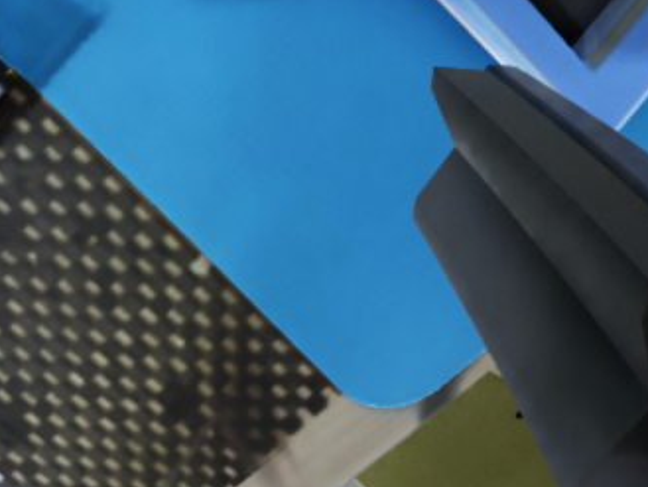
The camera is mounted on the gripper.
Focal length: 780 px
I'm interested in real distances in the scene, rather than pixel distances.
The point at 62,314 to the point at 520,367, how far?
around 0.135 metres
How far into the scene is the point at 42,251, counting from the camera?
around 0.175 metres
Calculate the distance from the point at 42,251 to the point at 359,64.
around 0.085 metres
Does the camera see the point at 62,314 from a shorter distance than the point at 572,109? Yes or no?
no
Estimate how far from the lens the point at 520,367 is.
around 0.073 metres
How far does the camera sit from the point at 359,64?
around 0.173 metres
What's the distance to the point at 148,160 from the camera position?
around 0.171 metres
